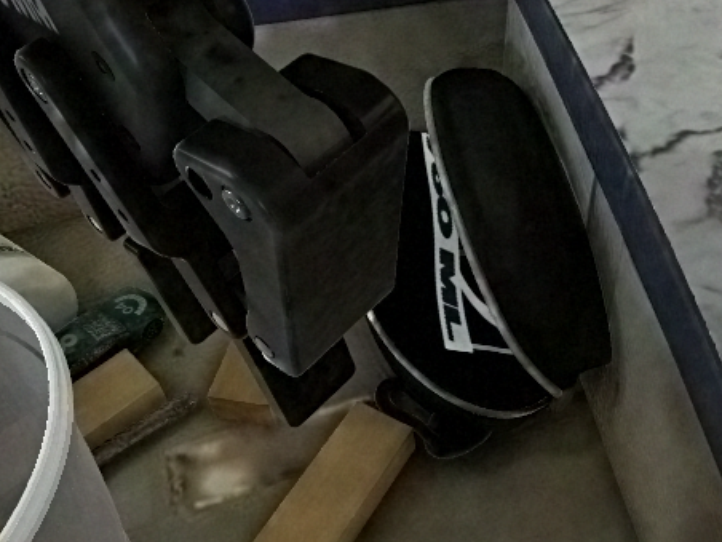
what depth is the spot at (535, 288) at
Measure in m.

Maybe 0.294 m.

Pick the farther one: the spot at (595, 434) or the spot at (88, 67).

The spot at (595, 434) is more distant.

At what distance from the camera does the spot at (234, 498) appear? Measure in m.

0.333 m or so.

In terms of distance from the camera, does the spot at (144, 223) exceed the spot at (639, 133)? Answer yes or no.

No

